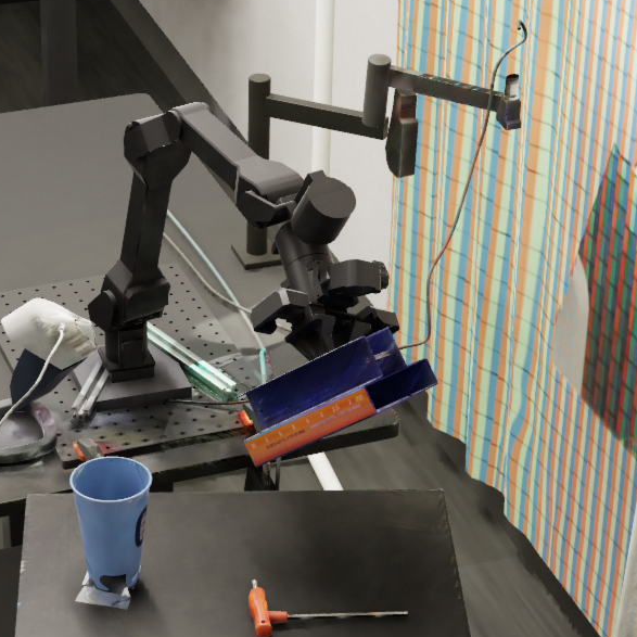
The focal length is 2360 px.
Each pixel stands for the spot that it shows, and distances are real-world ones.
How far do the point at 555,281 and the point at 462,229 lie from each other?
406 millimetres

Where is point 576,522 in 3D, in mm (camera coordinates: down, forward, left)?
(348, 4034, -441)

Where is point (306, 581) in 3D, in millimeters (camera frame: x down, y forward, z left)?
(297, 2670, 13)

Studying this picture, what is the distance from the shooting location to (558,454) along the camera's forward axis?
406.6 centimetres

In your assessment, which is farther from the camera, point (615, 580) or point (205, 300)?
point (615, 580)

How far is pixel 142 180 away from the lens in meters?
2.949

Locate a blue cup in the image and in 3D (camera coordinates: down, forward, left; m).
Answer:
[113, 492], at (0.195, 2.651, 0.230)

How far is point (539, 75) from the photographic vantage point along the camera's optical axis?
12.772 feet

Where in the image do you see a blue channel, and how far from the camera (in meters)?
(362, 384), 2.556 meters

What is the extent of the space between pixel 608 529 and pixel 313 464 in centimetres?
85.4

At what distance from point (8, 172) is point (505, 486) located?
116.6cm

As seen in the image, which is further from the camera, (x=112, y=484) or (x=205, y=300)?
(x=205, y=300)

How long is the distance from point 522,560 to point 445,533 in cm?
165.7

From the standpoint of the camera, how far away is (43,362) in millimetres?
3033

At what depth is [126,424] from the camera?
309.1 centimetres

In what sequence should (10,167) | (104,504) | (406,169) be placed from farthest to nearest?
(10,167) → (406,169) → (104,504)

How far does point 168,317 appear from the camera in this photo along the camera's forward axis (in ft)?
10.947

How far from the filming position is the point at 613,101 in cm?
366.0

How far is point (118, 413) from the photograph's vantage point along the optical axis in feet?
10.215
